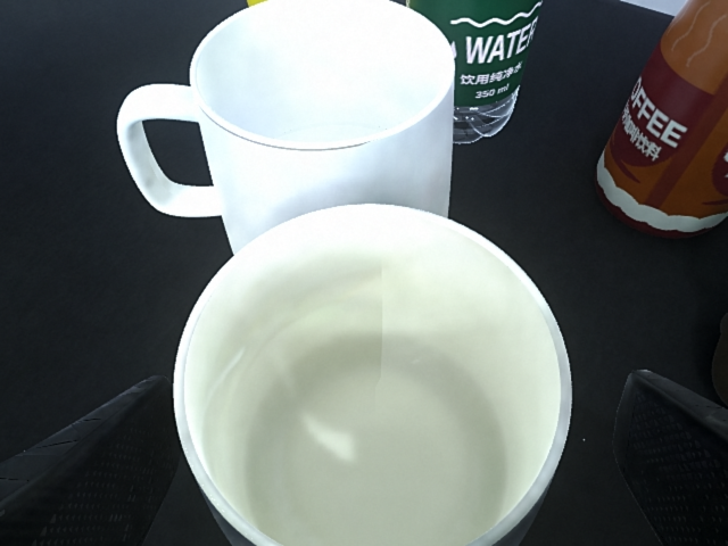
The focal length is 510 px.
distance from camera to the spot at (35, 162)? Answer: 10.5 inches.
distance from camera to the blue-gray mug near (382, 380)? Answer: 7.3 inches.
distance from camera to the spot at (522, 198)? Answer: 9.6 inches.
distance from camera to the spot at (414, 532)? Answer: 6.2 inches.
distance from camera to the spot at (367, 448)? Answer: 6.8 inches.
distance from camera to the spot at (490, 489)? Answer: 6.3 inches.
